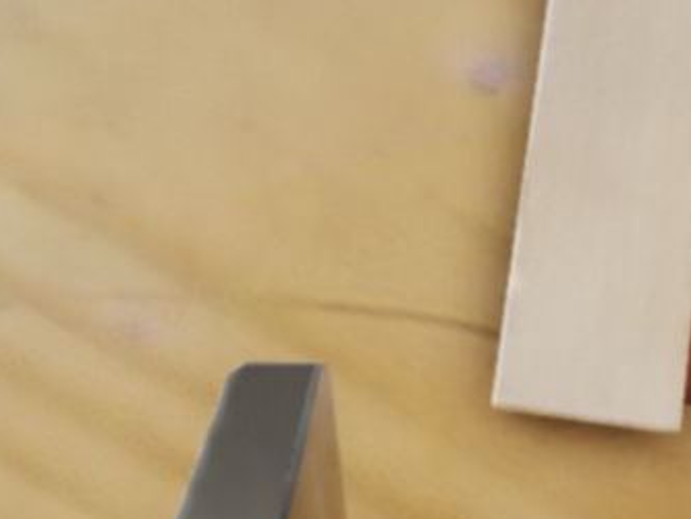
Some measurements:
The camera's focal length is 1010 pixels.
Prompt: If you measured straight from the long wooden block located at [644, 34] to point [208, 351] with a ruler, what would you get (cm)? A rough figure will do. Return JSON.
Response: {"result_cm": 8}

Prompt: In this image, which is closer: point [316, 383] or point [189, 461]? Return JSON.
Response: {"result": "point [316, 383]"}

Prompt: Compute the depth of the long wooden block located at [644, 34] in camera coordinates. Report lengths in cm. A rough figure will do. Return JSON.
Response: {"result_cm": 13}

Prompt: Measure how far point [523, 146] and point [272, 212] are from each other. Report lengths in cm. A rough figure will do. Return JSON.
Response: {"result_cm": 4}

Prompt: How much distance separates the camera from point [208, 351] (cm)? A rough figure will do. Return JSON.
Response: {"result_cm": 15}

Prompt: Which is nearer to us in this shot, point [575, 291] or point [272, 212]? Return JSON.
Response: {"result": "point [575, 291]"}

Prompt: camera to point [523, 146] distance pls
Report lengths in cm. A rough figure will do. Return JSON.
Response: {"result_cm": 15}

